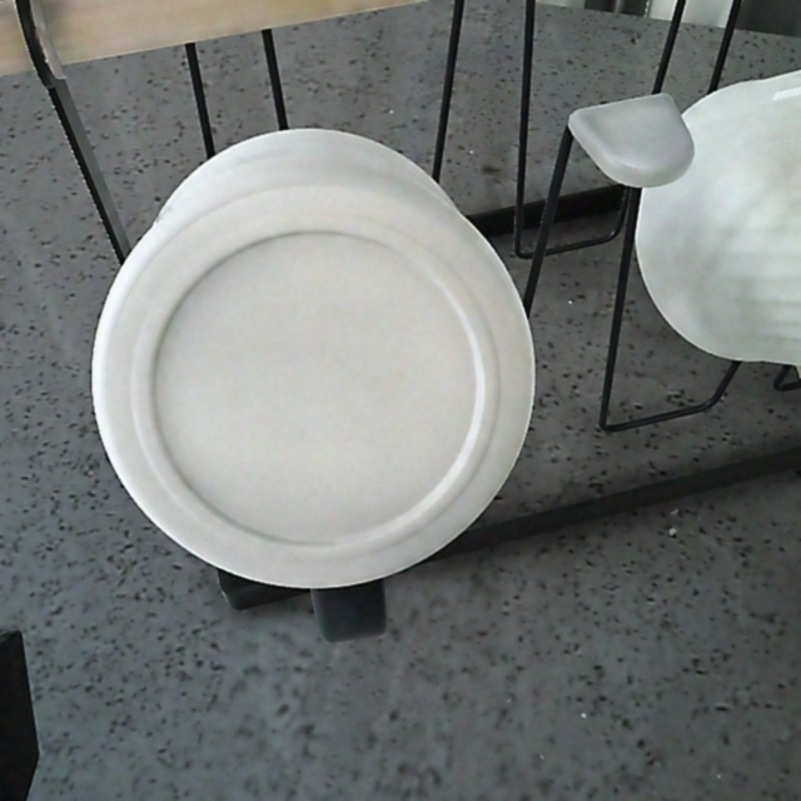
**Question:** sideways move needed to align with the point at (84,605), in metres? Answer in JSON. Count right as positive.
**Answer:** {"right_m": -0.104}

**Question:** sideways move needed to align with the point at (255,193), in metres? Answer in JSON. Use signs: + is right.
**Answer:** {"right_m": -0.028}

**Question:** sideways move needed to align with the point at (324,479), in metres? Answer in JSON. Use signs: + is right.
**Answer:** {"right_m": -0.018}

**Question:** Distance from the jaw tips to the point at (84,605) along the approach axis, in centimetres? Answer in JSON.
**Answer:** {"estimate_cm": 16.4}

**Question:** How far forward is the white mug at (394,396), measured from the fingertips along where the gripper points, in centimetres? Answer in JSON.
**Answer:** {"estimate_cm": 7.3}

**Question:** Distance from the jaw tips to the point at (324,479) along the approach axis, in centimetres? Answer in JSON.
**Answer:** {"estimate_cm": 7.1}

